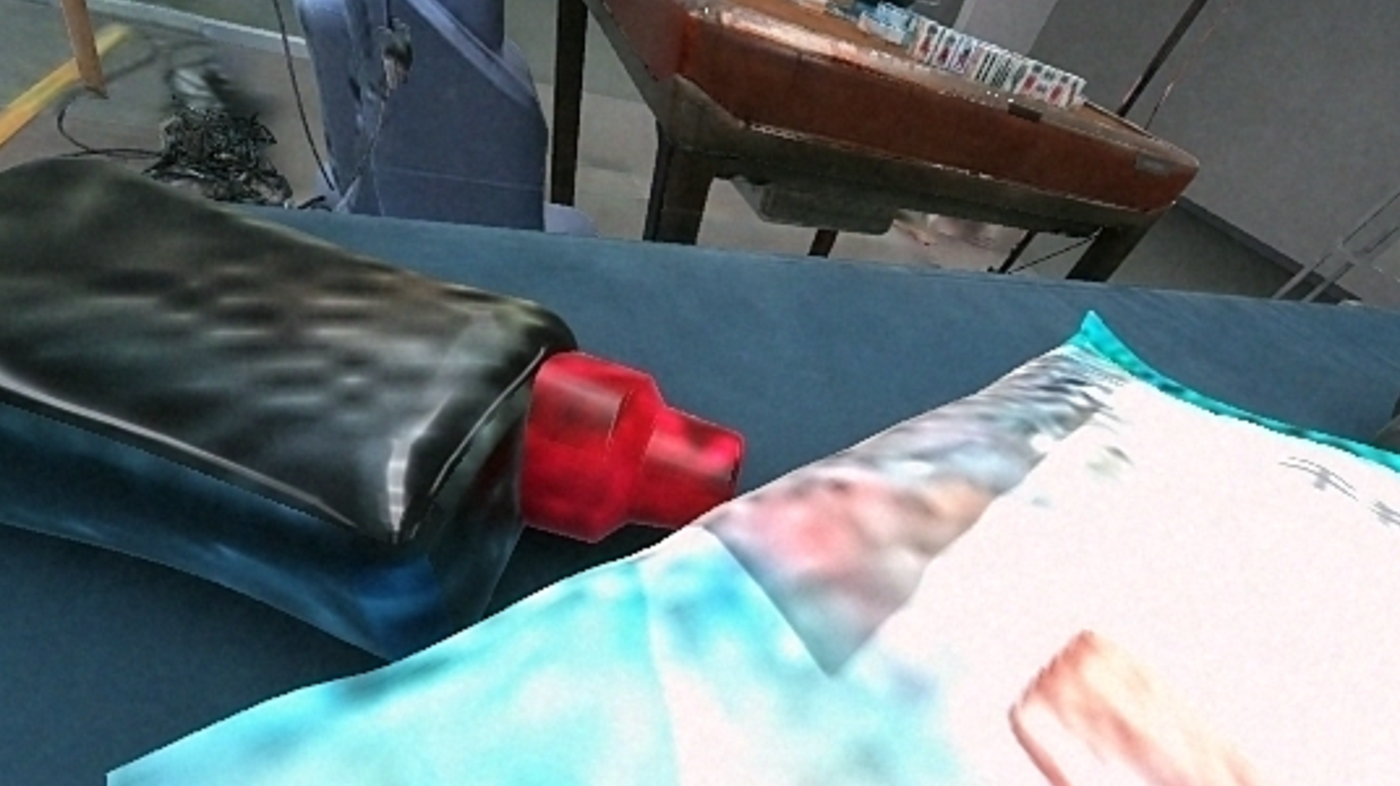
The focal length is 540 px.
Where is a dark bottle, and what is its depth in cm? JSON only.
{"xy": [74, 348], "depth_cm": 5.5}
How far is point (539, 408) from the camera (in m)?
0.073
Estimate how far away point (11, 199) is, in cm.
6.6
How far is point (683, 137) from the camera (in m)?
0.615
